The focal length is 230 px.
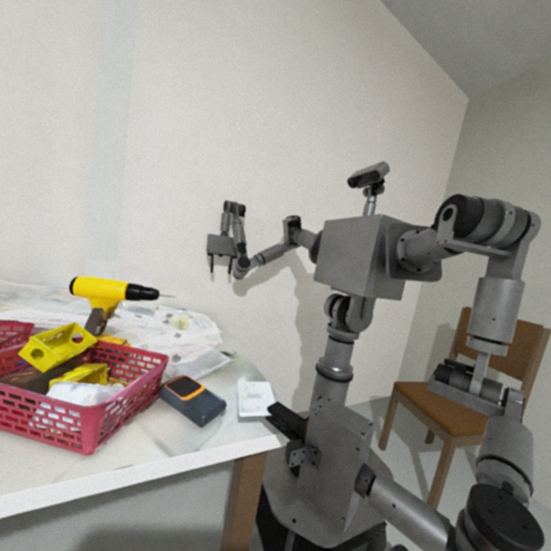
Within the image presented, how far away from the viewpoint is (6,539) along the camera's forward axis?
30.27 inches

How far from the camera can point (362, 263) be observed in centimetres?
67.9

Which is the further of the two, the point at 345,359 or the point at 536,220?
the point at 345,359

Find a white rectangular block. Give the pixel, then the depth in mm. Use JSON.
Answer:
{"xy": [248, 395], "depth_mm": 450}

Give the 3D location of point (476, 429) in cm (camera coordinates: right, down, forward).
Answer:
(95.3, 73.3, 97.4)

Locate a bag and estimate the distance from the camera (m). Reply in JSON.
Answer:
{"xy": [198, 319], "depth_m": 0.901}

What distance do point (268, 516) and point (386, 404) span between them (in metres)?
1.47

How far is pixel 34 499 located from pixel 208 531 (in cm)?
89.9

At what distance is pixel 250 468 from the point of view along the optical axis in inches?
18.65

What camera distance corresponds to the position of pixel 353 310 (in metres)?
0.74

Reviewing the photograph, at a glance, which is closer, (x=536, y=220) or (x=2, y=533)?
(x=536, y=220)

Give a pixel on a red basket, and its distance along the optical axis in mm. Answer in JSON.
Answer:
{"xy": [86, 437], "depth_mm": 332}

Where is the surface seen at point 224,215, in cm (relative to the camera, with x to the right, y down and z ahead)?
(-22.0, -26.0, 103.9)

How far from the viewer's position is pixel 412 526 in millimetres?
230

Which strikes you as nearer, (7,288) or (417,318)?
(7,288)

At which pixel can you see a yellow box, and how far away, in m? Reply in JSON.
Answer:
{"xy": [53, 347], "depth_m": 0.472}

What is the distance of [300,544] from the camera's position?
2.330ft

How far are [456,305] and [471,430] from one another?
3.165 feet

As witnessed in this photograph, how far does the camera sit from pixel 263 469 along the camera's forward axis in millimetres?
487

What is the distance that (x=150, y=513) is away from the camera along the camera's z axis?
882mm

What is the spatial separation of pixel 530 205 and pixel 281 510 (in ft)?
6.88
